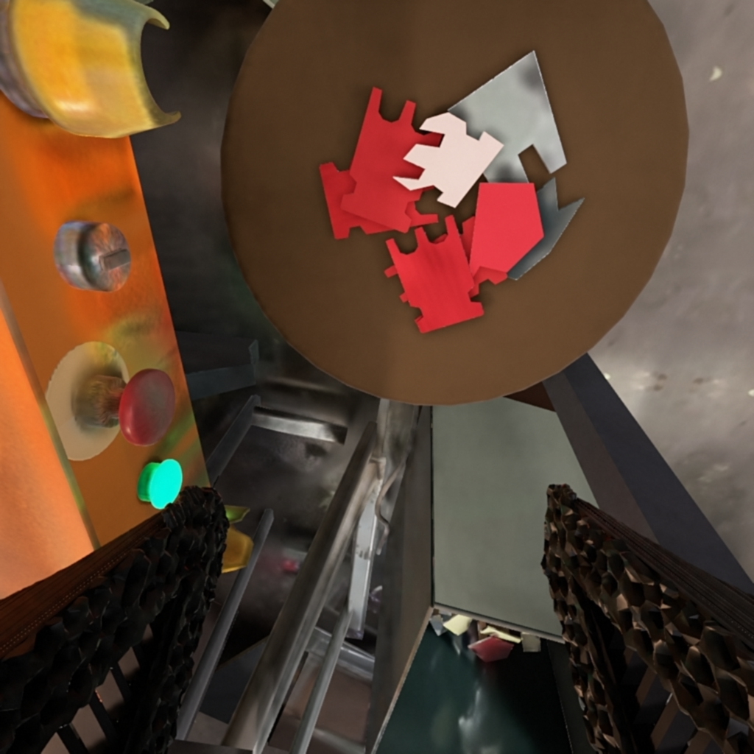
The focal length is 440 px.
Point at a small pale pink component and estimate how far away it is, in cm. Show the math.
Location: (458, 167)
Endpoints: (417, 144), (478, 177)
Size in the image = √((478 - 417)² + (177 - 144)²) = 69 px
Physical size ≈ 4.5 cm
Distance = focal length × physical size / size in the image = 440 × 4.5 / 69 = 28.7 cm
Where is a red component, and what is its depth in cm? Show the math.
Location: (426, 289)
Endpoints: (419, 227), (451, 324)
Size in the image = √((451 - 419)² + (324 - 227)²) = 102 px
Physical size ≈ 7.5 cm
Distance = focal length × physical size / size in the image = 440 × 7.5 / 102 = 32.4 cm
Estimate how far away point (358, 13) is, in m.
0.259
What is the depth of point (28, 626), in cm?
4.9
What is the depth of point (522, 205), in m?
0.291
